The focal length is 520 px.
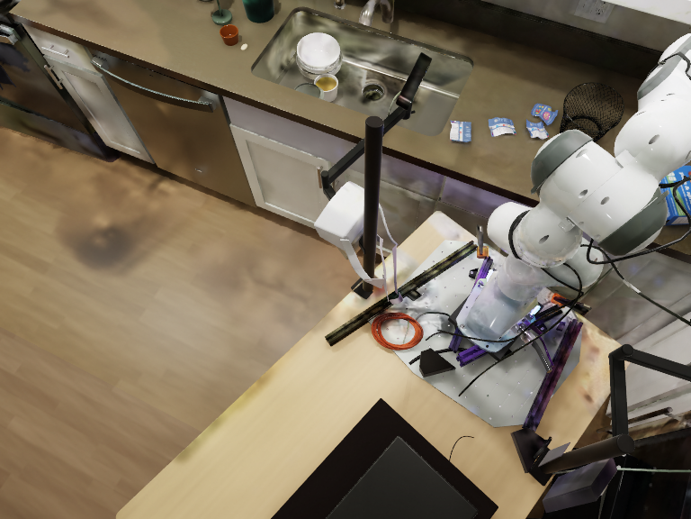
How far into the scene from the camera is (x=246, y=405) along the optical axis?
137.2cm

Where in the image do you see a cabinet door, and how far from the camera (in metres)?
(100, 76), 2.117 metres

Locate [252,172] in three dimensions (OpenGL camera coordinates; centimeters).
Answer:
(-40.1, 37.4, -223.4)

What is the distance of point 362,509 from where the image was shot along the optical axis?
1155mm

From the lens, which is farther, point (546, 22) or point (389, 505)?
point (546, 22)

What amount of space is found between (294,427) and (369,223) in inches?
22.75

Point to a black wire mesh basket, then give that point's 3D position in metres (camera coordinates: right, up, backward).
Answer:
(574,117), at (0.746, 0.462, -1.689)

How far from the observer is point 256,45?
1871 millimetres

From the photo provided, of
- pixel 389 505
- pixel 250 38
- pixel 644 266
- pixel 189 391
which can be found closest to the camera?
pixel 389 505

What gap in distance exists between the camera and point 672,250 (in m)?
1.480

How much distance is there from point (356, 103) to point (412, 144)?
43.1cm

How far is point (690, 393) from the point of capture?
1.549m

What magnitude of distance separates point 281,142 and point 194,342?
1008mm

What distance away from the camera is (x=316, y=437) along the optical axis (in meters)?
1.332

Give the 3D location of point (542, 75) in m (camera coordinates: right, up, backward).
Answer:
(0.673, 0.630, -1.774)

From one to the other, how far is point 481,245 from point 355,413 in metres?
0.604

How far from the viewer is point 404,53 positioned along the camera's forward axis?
1.928 m

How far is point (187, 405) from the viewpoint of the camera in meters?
2.222

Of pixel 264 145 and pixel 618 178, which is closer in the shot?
pixel 618 178
